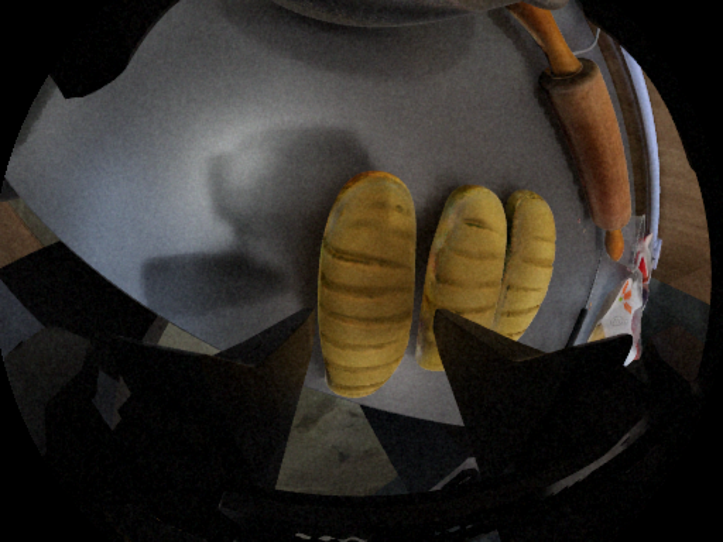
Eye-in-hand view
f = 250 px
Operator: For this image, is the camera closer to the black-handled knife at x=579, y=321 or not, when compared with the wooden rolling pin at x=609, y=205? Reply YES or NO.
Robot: NO
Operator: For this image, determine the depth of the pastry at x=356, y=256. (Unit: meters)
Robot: 0.098 m
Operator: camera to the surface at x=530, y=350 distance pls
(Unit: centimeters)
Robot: 6.0 cm
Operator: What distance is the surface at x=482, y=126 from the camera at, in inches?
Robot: 5.3 in
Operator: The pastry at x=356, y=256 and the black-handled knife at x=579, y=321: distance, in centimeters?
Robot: 42.0 cm
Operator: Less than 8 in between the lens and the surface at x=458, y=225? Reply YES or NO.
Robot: YES
